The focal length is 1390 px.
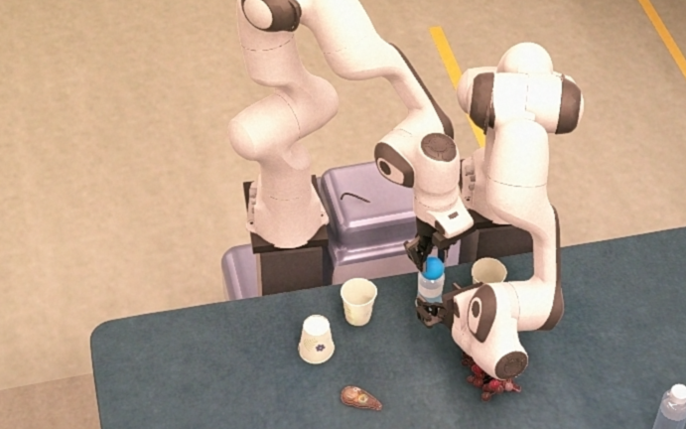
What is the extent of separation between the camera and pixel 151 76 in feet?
15.195

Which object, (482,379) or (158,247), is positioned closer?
(482,379)

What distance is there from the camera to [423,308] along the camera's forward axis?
287.2 cm

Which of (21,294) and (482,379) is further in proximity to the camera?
(21,294)

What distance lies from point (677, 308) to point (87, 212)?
75.94 inches

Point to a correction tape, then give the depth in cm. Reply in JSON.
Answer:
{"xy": [359, 397], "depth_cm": 283.4}

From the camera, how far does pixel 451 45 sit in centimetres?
475.4

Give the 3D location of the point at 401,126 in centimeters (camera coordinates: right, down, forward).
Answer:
(11.6, -17.3, 275.1)

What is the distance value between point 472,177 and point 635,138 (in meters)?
1.451

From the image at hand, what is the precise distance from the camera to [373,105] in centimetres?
454.6

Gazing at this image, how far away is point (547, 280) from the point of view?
2.667 m

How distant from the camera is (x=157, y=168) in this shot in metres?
4.345

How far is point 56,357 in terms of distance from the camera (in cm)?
384.6

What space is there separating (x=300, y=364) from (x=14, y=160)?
180.0cm

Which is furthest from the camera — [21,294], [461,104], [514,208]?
[21,294]

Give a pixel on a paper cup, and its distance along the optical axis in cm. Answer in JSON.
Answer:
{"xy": [318, 338], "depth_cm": 286.3}

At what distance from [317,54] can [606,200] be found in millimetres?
1116

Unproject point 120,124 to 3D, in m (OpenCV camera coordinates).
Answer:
(-0.715, -0.289, 4.476)

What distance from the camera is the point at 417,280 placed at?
306.5cm

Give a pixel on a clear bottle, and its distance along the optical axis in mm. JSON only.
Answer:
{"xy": [675, 418], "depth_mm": 2672}
